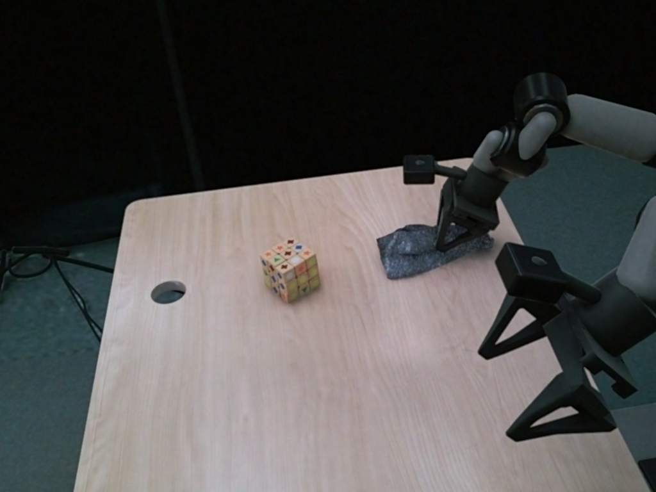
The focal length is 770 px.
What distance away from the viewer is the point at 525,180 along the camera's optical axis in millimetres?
2448

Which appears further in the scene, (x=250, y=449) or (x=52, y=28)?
(x=52, y=28)

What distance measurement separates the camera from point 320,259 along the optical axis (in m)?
1.122

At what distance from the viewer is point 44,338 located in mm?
2048

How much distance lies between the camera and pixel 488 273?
106.4 centimetres

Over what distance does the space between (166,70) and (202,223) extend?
0.990 meters

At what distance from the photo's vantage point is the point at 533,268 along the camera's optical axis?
1.827 feet

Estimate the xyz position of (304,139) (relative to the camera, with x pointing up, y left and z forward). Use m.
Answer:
(0.342, 0.076, 2.475)

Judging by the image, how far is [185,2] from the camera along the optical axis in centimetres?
212.2

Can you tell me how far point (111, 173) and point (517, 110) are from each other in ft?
5.246

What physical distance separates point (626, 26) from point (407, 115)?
719 millimetres

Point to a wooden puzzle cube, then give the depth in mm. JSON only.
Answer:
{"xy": [282, 267], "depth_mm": 1023}

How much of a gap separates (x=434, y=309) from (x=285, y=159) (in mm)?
1565

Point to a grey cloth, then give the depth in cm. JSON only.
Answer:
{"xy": [418, 246], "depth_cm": 107.3}

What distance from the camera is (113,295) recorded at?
43.13 inches

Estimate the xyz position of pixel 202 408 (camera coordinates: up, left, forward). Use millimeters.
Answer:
(-194, 150, 915)

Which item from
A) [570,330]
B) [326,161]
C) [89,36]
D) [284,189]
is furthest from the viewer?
[326,161]

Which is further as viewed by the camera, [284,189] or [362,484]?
[284,189]

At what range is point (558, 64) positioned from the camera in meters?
2.401
